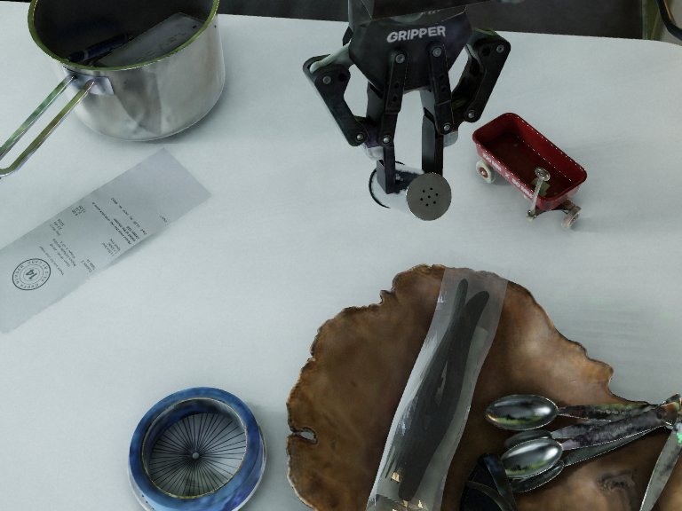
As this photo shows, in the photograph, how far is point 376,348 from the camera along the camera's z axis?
0.73m

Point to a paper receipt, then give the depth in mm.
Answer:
[125,220], 858 mm

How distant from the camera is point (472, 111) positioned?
646mm

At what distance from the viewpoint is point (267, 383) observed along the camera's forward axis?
758 millimetres

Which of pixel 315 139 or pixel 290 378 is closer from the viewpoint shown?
pixel 290 378

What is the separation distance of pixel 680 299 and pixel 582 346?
12.3 centimetres

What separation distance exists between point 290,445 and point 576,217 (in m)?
0.33

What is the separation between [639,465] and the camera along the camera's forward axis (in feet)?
2.16

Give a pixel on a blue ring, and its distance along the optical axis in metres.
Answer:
(160,413), 0.710 metres

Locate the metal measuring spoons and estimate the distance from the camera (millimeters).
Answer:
(622, 422), 673 millimeters

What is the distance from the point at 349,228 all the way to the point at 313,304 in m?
0.08

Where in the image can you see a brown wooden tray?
(327, 474)

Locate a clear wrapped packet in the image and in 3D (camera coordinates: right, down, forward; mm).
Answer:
(448, 381), at (78, 91, 696)

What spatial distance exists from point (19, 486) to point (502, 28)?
2.837 feet

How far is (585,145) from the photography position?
0.88 metres

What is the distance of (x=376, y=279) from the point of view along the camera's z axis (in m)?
0.81

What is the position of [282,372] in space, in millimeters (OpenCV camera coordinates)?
(-46, 92, 763)

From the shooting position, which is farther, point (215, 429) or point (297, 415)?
point (215, 429)

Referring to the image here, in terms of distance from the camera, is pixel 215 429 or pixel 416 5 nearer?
pixel 416 5

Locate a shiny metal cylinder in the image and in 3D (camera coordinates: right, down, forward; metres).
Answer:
[420, 198], at (0.053, -0.038, 0.640)

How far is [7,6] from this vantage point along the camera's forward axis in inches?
40.99

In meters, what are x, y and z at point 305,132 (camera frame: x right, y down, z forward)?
(-0.033, -0.116, 0.910)

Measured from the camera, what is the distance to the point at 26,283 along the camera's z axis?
0.83 m
